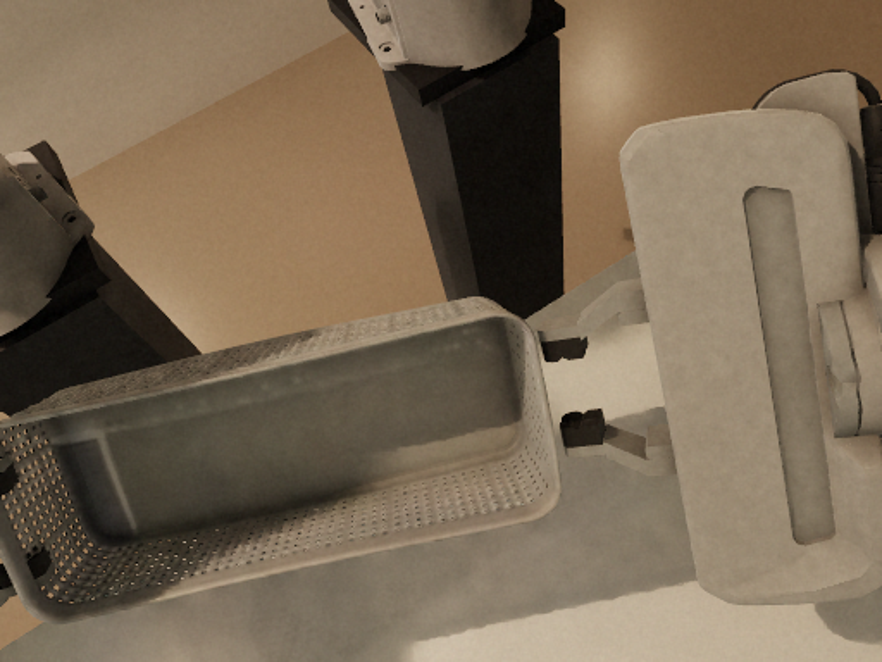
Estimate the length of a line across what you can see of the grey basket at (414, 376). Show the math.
Real span ≈ 10.6 cm
Edges: (245, 343), (294, 570)
Apparent span = √((294 - 245)² + (570 - 343)²) = 232 px
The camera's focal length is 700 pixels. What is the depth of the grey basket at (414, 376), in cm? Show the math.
Depth = focal length · real span / apparent span = 700 · 10.6 / 232 = 32.0 cm
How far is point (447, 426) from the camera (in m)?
0.360
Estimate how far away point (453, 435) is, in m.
0.361
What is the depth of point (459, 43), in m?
0.653
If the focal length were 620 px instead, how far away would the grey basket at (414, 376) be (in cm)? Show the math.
Depth = focal length · real span / apparent span = 620 · 10.6 / 232 = 28.3 cm
